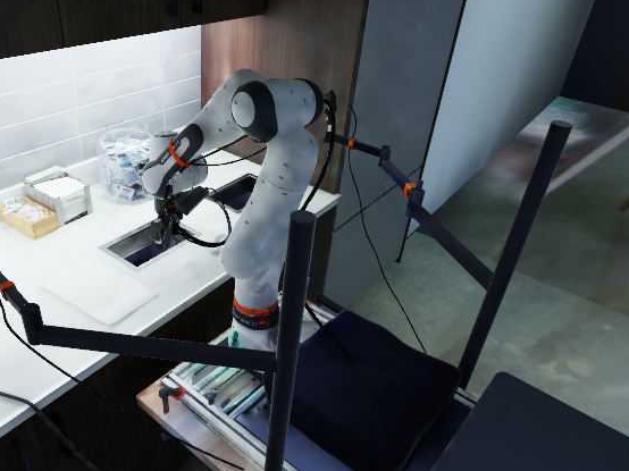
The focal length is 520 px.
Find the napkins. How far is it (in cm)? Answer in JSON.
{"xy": [56, 173], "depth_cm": 180.2}
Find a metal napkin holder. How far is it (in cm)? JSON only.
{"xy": [56, 204], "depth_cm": 168.1}
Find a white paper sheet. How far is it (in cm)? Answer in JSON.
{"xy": [94, 275], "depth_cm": 152.1}
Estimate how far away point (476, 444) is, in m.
1.007
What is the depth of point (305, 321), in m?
1.529
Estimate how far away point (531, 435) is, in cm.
103.2
